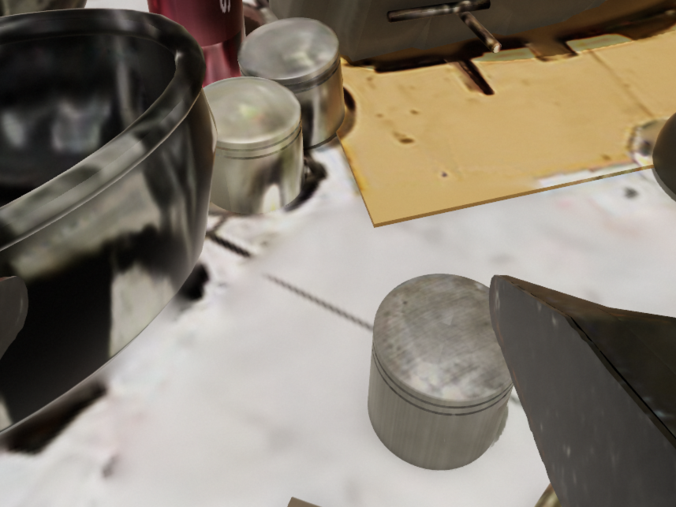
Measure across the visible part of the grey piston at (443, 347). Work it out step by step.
True size ≈ 7.5 cm
Edge pixels: (434, 469), (449, 274)
Size in pixels = √((449 - 434)² + (469 - 274)²) = 196 px
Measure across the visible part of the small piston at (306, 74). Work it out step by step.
True size ≈ 7.0 cm
Edge pixels: (263, 25), (343, 117)
Size in pixels = √((343 - 263)² + (117 - 25)²) = 122 px
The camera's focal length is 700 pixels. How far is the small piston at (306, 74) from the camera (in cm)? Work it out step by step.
Depth = focal length · true size / size in pixels = 700 · 7.0 / 122 = 40.2 cm
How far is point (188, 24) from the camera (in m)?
0.401
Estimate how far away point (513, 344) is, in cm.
9.6
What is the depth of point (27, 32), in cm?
29.6
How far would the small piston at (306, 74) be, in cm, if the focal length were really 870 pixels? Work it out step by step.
Depth = focal length · true size / size in pixels = 870 · 7.0 / 122 = 49.9 cm
